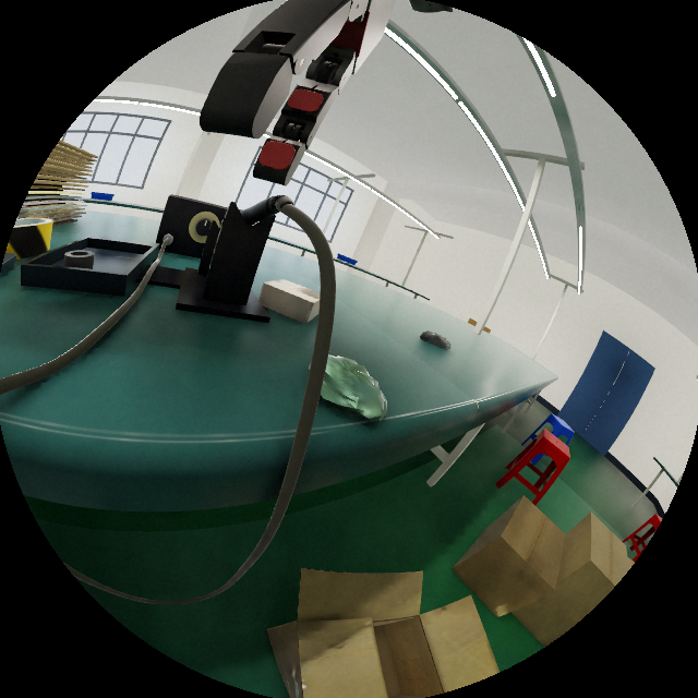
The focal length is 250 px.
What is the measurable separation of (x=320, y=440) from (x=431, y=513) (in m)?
1.184

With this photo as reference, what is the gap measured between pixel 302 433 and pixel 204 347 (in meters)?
0.082

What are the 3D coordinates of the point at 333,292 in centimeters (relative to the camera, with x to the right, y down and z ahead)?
(-0.5, -1.9, 8.0)

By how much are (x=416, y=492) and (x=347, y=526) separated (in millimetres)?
441

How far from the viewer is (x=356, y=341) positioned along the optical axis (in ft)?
0.775

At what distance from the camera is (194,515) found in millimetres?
551

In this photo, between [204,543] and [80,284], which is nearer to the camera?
[80,284]

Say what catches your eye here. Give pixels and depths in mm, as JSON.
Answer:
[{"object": "dark soldering iron", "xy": [257, 213], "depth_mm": 132}, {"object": "open cardboard box", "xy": [343, 613], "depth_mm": 313}, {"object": "cord", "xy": [303, 438], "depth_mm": 80}, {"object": "small white carton", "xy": [285, 295], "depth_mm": 216}]

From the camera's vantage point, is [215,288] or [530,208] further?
[530,208]

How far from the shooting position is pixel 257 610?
0.361m

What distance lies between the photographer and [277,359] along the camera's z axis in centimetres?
14.4

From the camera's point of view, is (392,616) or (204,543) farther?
(204,543)

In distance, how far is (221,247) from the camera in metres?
0.153

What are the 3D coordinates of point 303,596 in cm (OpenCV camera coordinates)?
(-9.4, 51.2, 31.9)

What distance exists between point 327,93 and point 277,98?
13.5 centimetres

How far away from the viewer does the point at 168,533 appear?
1.455 ft

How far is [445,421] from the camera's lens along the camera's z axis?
0.167 metres

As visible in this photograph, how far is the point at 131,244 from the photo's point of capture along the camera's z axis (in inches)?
7.60
